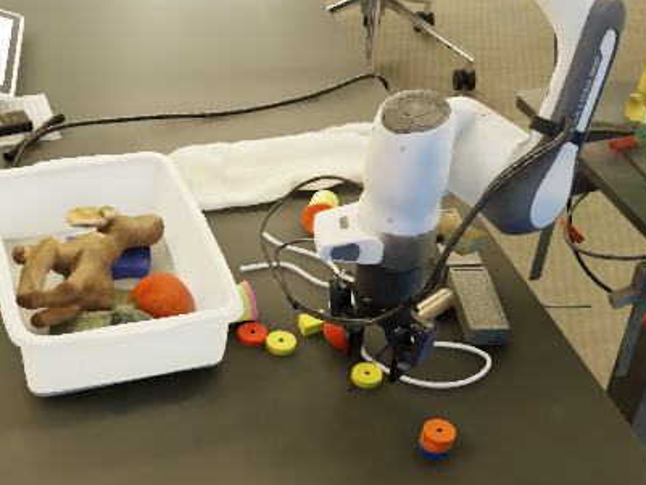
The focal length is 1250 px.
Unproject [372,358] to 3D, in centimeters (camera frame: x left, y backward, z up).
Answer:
(-6.1, -151.4, -14.1)

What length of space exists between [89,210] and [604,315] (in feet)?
5.120

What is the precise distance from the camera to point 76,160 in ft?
5.350

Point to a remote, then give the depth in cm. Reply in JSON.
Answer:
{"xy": [16, 120], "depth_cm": 184.2}

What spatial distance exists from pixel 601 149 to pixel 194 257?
1.994 ft

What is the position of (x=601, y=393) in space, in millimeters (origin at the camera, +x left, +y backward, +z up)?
(-333, -1499, -182)

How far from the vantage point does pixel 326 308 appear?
158.3 centimetres

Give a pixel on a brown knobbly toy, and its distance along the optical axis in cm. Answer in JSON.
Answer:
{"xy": [66, 302], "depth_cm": 146.1}

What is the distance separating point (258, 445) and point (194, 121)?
2.275 ft

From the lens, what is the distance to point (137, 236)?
158.0 cm

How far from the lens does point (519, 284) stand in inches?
65.35

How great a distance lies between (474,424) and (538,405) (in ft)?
0.294

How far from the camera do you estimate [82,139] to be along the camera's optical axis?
6.085ft

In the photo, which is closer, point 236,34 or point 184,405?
point 184,405

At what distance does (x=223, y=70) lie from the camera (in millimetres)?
2060

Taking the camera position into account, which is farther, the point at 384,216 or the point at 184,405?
the point at 184,405

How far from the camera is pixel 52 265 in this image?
149.2 cm

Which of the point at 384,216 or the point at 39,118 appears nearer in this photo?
the point at 384,216

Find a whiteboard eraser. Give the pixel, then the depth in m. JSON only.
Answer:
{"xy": [471, 302], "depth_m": 1.577}

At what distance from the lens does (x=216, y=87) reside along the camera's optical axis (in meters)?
2.012
